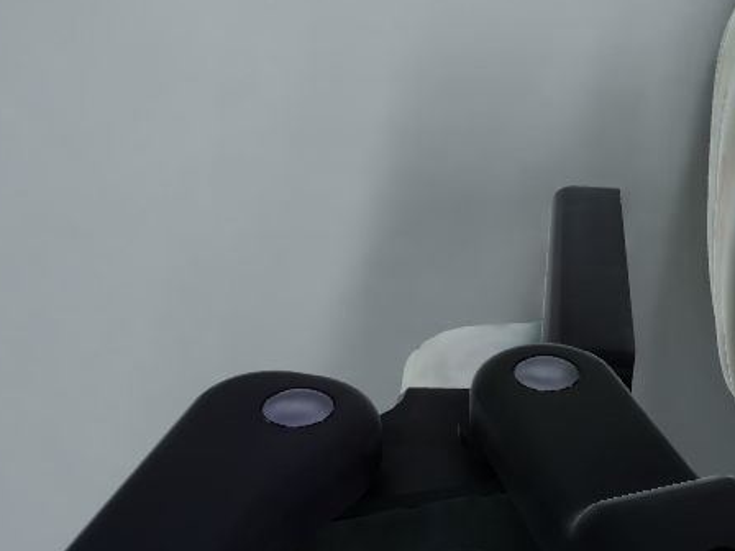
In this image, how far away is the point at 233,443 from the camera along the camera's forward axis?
4.45 inches

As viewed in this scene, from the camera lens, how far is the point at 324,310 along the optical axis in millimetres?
241

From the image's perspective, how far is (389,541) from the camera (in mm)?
117

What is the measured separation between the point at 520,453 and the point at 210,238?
133mm

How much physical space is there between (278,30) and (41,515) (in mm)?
87

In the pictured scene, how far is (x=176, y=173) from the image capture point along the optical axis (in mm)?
237

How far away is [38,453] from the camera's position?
254 mm

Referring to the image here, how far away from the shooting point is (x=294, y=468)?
0.110 m

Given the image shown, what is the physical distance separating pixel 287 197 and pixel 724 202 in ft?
0.267

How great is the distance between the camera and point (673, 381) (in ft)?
0.777

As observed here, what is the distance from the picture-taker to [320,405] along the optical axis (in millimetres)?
117

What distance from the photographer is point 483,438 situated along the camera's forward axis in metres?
0.119

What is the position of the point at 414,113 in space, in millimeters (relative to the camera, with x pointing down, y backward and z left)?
(-23, -229, -7)

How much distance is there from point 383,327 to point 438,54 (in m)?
0.043

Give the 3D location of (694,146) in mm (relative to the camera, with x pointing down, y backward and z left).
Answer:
(-18, -225, -47)

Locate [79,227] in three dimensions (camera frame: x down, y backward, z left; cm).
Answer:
(-0.7, -24.1, 4.3)
